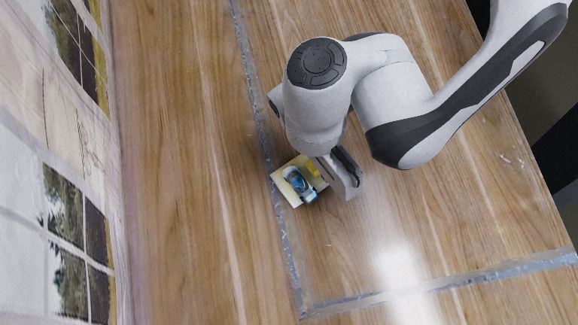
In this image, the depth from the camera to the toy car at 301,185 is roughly 32.9 inches.
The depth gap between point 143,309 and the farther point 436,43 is 7.1 inches.
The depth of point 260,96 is 37.0 inches.
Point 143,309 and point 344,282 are 13.1 inches apart.
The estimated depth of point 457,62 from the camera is 37.6 inches.
